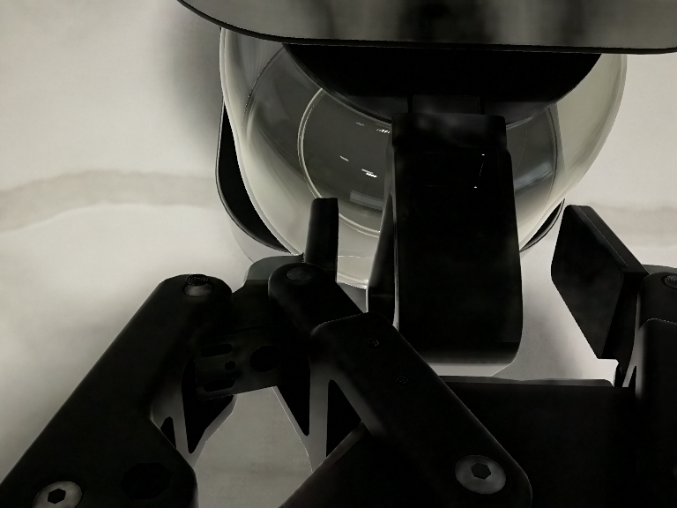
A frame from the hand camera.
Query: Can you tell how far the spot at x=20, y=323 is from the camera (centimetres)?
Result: 27.7 cm.
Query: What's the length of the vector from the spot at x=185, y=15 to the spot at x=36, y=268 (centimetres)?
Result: 15.0 cm.
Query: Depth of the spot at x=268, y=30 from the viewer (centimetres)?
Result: 12.1 cm.
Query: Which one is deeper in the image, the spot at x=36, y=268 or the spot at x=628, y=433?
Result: The spot at x=36, y=268.
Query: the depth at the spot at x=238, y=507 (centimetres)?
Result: 25.5 cm.
